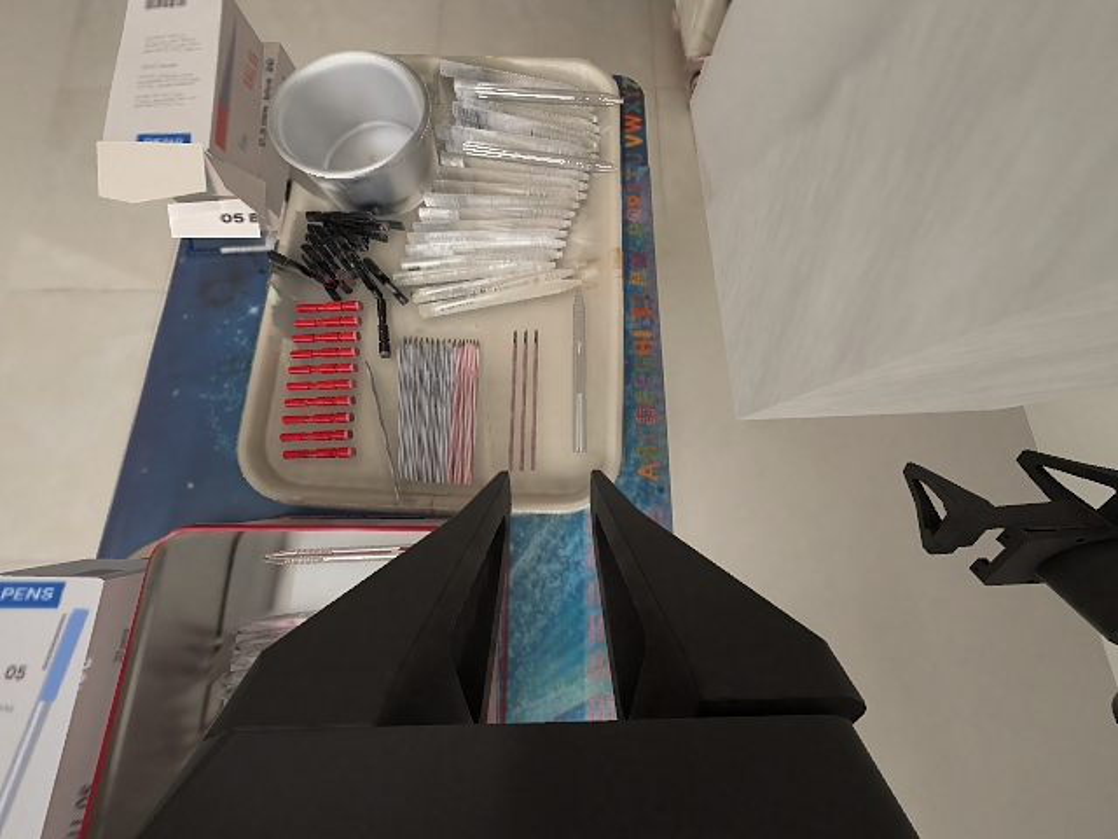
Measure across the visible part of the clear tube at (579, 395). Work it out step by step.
Physical size ≈ 12.5 cm
Edges: (579, 290), (579, 452)
Size in the image = 452 − 290 = 162 px
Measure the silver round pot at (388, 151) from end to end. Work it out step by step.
Physical size ≈ 11.0 cm
Edges: (315, 183), (415, 70)
Size in the image = √((415 − 315)² + (183 − 70)²) = 151 px
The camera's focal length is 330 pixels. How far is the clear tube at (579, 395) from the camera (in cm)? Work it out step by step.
Distance = focal length × physical size / size in the image = 330 × 12.5 / 162 = 25.5 cm
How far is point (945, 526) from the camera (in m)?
0.273
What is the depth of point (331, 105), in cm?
26.8
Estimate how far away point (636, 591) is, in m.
0.060
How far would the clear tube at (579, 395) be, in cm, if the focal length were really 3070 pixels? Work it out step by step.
Distance = focal length × physical size / size in the image = 3070 × 12.5 / 162 = 236.9 cm
